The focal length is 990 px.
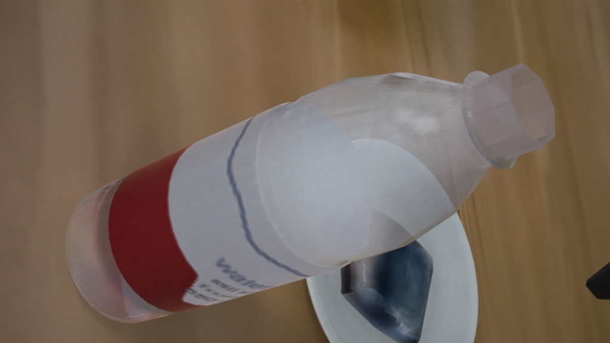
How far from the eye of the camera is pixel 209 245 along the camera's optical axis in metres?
0.36

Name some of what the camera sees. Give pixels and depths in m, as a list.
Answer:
- water bottle [244, 237]: 0.348 m

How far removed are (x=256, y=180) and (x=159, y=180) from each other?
0.06m

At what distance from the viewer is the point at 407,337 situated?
1.785 ft

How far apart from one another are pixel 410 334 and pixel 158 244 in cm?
21.2

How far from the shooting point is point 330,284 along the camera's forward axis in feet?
1.75

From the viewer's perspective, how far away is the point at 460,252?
615mm

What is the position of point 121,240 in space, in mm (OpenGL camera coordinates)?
(-72, -27, -388)

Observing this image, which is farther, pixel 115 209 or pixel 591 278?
pixel 591 278

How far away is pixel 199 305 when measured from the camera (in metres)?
0.40

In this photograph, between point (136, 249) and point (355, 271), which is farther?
point (355, 271)

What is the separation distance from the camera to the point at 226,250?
35.6 centimetres

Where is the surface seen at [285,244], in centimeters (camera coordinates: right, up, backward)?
(-0.7, -2.5, -34.1)

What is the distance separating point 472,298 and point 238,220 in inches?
11.66

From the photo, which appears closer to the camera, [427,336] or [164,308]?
[164,308]

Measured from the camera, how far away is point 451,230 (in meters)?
0.62

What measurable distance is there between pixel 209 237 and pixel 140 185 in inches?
1.86

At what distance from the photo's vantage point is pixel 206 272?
0.37 metres
